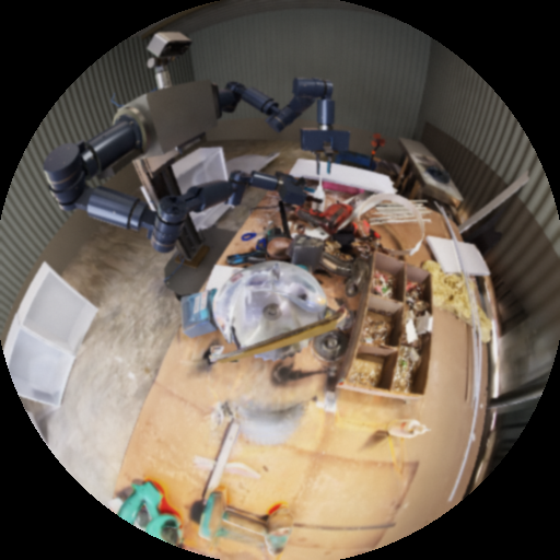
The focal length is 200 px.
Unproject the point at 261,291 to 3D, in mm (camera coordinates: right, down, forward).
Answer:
(-35, 23, 385)

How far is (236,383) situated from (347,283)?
38.2 cm

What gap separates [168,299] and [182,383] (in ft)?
4.042

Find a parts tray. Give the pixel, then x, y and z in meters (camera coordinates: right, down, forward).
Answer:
[386, 382], at (0.239, 0.229, 0.356)

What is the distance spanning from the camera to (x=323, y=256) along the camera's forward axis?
0.514 metres

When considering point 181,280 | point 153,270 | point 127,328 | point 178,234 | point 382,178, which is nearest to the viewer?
point 178,234

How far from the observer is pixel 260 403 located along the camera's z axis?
0.394m

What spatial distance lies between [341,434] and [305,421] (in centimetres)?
9.4

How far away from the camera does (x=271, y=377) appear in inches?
16.87

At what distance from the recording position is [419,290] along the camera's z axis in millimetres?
508

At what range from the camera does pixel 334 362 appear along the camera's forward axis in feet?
1.456

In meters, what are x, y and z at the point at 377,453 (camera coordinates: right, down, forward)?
(0.235, 0.416, 0.300)

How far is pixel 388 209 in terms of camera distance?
2.522ft

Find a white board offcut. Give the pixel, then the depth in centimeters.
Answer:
(448, 260), 57.8 centimeters

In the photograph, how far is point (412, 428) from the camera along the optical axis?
257 mm

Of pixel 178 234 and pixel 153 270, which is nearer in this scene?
pixel 178 234

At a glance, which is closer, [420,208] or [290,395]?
[290,395]

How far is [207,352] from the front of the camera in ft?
1.517

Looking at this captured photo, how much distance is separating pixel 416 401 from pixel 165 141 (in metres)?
0.994

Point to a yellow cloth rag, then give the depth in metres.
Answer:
(454, 296), 0.502 metres
